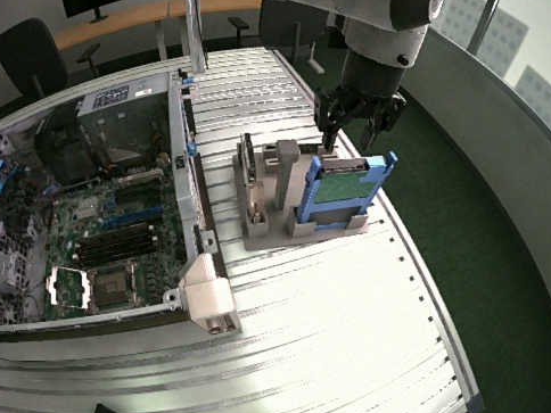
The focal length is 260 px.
> I need the actual distance from the spot at (496, 230) to the gpu at pixel (257, 197), not the on-screen one.
1. 2079 millimetres
2. 1128 millimetres
1. 2079 millimetres
> Estimate the depth separation of the hard drive at pixel (320, 204) relative to the spot at (204, 236).
1. 117 millimetres
2. 186 millimetres
1. 117 millimetres
> How far from the camera would you say the spot at (306, 165) is?
1. 283 millimetres
2. 511 millimetres
2. 511 millimetres
